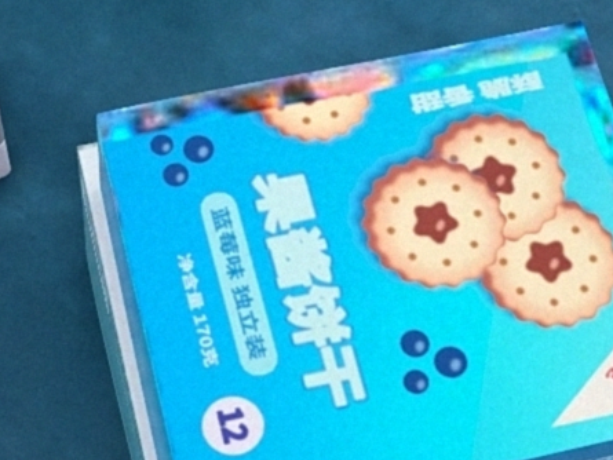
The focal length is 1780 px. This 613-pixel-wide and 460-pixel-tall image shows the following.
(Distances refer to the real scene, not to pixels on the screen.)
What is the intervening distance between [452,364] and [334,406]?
38 millimetres

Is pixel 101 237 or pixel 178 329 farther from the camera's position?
pixel 101 237

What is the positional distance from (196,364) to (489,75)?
0.135m

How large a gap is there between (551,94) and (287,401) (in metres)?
0.134

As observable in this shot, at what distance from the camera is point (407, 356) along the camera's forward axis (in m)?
0.524

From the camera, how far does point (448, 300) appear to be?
532 mm

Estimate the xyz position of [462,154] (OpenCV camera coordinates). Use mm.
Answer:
(48, -23, 553)

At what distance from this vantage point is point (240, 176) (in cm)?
54.5

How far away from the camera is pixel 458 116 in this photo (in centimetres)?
55.9

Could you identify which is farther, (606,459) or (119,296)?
(119,296)

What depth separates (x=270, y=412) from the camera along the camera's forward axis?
1.686 ft

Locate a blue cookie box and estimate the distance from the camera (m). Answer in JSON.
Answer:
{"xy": [239, 267], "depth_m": 0.533}

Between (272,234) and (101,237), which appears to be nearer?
(272,234)

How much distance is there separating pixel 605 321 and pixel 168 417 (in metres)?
0.133

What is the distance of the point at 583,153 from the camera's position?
0.556m

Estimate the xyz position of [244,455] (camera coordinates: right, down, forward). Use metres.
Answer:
(-0.018, 0.064, 0.508)

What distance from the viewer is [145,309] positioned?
52.5 centimetres

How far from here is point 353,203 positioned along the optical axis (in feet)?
1.785
